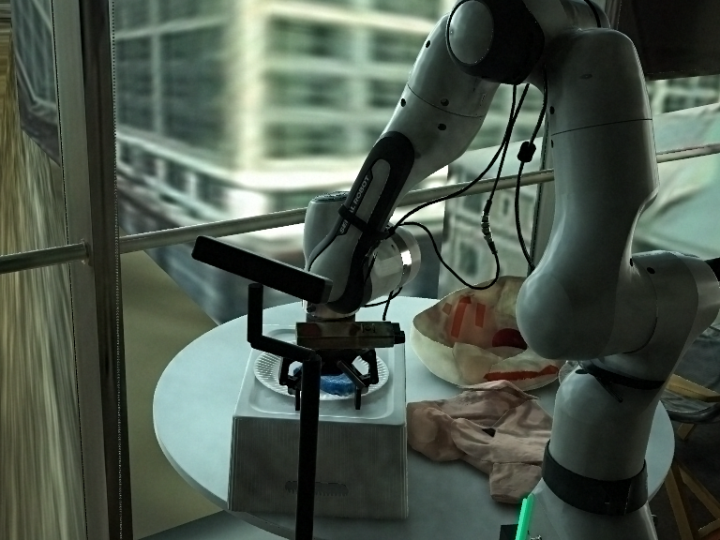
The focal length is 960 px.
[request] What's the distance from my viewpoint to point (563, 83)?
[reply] About 1030 mm
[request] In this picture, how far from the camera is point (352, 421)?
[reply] About 1467 mm
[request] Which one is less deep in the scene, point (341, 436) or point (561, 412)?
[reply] Point (561, 412)
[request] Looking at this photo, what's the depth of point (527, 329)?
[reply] About 1013 mm
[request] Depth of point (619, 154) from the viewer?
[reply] About 1009 mm
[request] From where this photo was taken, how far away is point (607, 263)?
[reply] About 996 mm
